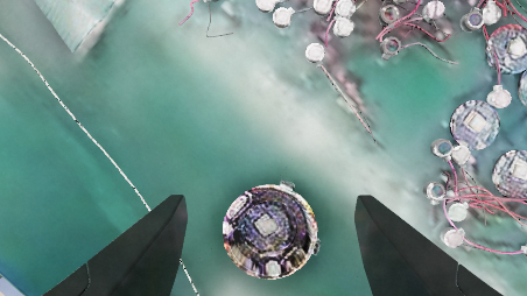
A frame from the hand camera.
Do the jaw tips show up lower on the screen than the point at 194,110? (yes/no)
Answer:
Yes.
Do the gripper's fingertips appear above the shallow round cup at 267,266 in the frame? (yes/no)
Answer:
Yes.
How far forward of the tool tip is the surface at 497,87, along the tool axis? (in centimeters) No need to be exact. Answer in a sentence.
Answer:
Counting only the direction the gripper points, the surface at 497,87 is ahead of the jaw tips by 5 cm.
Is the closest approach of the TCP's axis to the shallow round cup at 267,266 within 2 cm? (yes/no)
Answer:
no
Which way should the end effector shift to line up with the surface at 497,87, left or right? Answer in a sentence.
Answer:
Relative to my fingers, the surface at 497,87 is on my right.
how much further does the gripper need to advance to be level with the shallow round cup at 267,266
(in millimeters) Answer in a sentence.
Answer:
The axial distance from the jaws to the shallow round cup at 267,266 is 15 mm.
